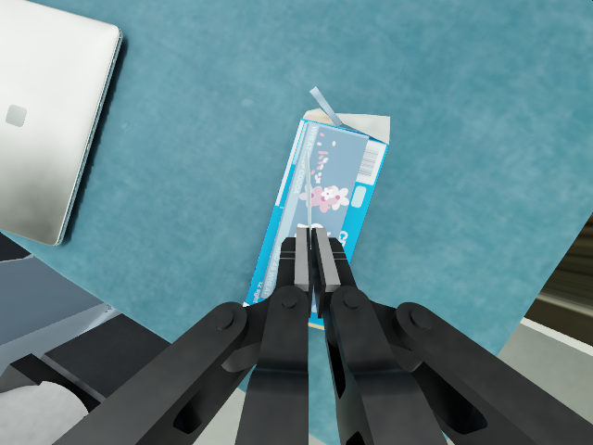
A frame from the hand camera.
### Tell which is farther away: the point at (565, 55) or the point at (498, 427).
the point at (565, 55)

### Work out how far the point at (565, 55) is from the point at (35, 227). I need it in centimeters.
74.5 centimeters

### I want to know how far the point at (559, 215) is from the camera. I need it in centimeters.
24.1 centimeters

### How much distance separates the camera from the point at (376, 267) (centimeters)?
24.5 centimeters

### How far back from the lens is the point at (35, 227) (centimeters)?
23.7 centimeters

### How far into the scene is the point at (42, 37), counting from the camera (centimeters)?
23.6 centimeters

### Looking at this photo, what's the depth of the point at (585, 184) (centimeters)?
24.0 centimeters

